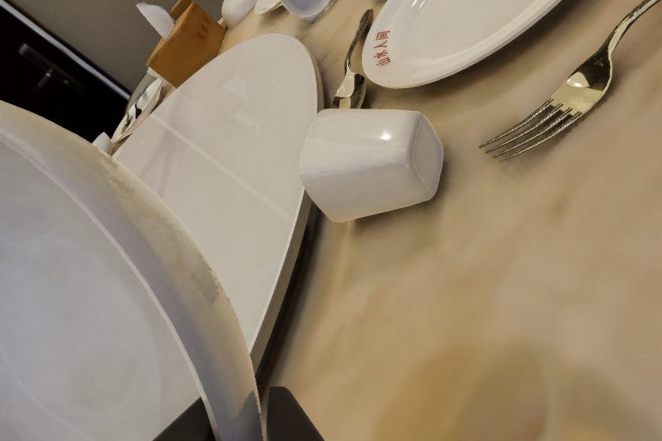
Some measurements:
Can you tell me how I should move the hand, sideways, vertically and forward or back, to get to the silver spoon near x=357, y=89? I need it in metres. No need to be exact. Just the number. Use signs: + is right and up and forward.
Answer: 0.08, 0.04, 0.38
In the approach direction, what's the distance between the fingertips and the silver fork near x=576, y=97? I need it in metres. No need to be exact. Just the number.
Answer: 0.19
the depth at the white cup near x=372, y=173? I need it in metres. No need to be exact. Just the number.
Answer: 0.28
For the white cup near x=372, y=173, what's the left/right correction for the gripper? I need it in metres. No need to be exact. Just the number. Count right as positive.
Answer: 0.06
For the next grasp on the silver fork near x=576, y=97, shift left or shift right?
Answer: right
